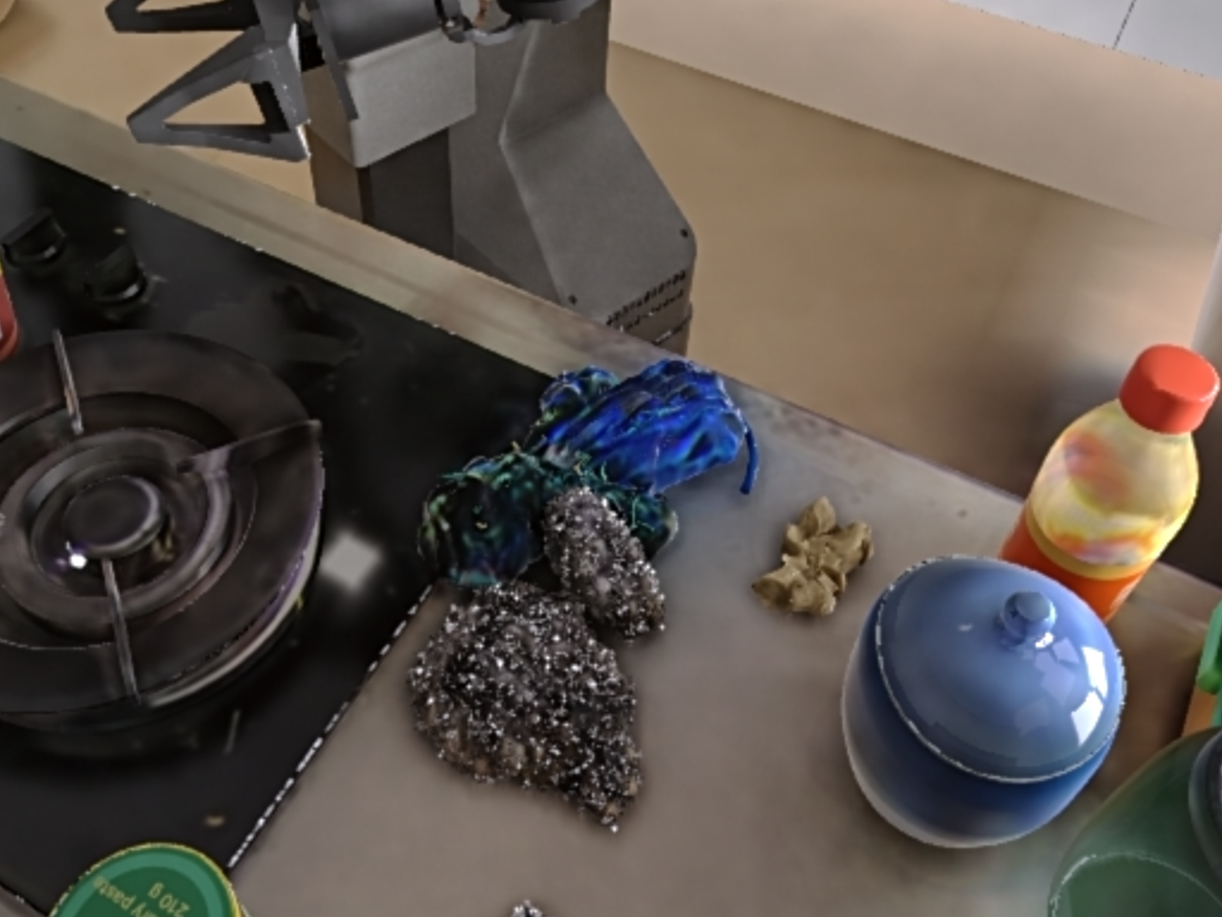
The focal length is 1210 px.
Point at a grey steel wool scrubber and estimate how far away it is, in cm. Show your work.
Pixel: (500, 688)
Endpoints: (506, 780), (605, 501)
Apparent size = √((605 − 506)² + (780 − 501)²) = 296 px
Real size ≈ 15.7 cm
Depth = focal length × real size ÷ apparent size = 1210 × 15.7 ÷ 296 = 64.2 cm
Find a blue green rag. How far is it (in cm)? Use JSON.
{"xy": [679, 435], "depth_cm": 72.0}
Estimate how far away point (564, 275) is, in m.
1.393
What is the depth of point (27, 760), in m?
0.609
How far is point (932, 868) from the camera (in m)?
0.595
